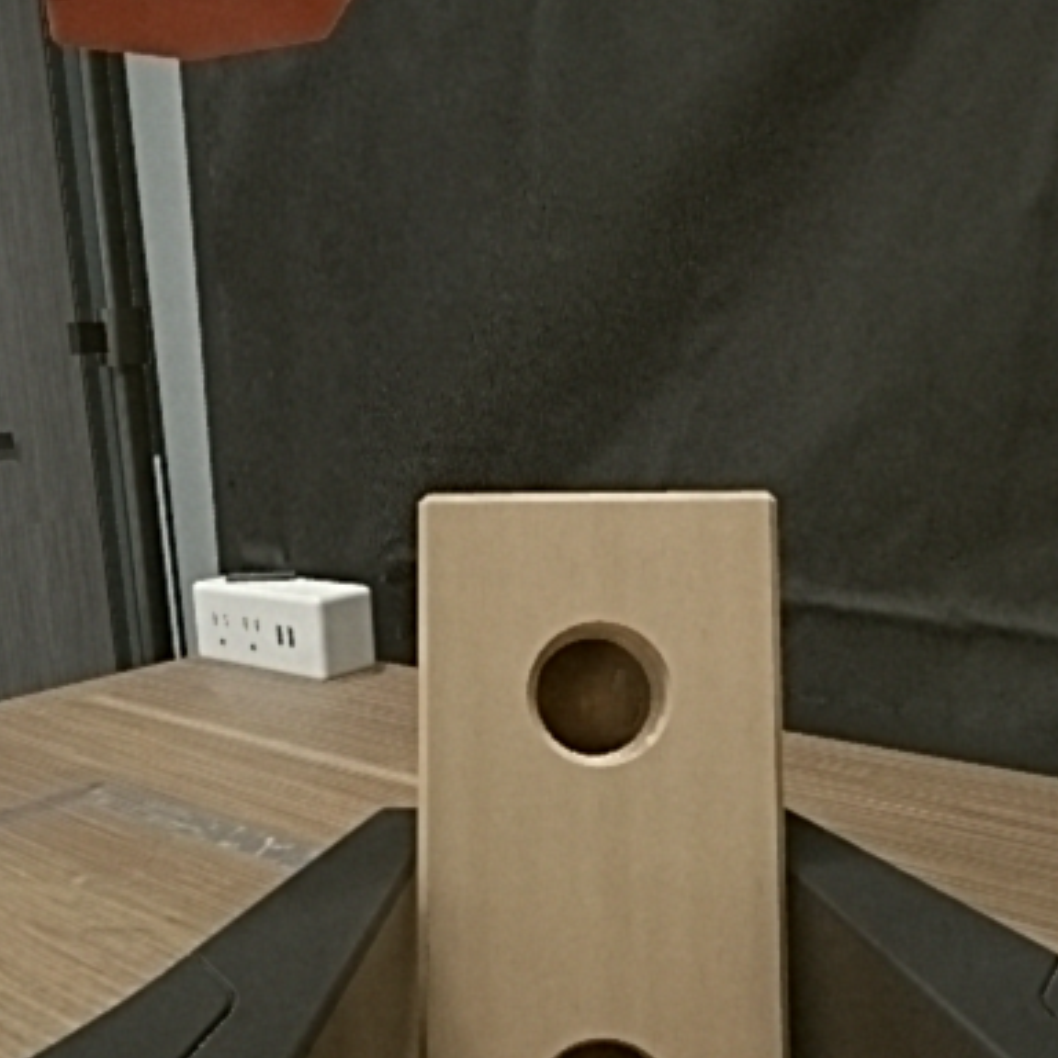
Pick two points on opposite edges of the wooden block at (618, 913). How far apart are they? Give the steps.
Physical size ≈ 2.6 cm
Edges: (419, 913), (784, 913)
Size in the image = 784 - 419 = 365 px
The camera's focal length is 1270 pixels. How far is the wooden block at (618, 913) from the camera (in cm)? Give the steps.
Depth = focal length · physical size / size in the image = 1270 · 2.6 / 365 = 9.0 cm
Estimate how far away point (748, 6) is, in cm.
63.5
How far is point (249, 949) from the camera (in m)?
0.08
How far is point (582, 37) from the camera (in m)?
0.70
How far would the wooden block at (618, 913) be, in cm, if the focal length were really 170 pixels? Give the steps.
Depth = focal length · physical size / size in the image = 170 · 2.6 / 365 = 1.2 cm
